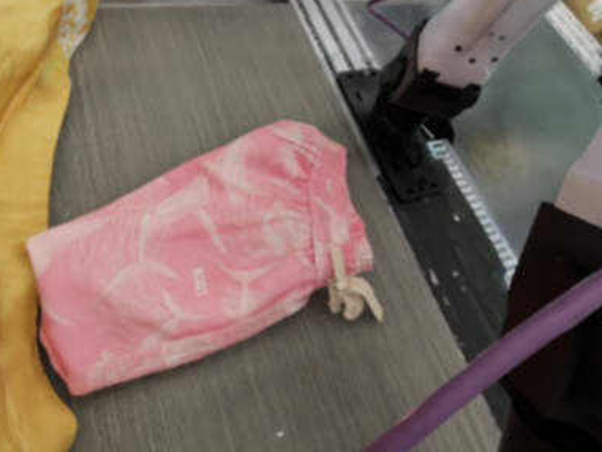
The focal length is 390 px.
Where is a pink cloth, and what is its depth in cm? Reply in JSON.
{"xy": [176, 269], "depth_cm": 32.9}
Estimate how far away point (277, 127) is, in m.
0.415
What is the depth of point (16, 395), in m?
0.254
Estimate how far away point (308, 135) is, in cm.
41.1
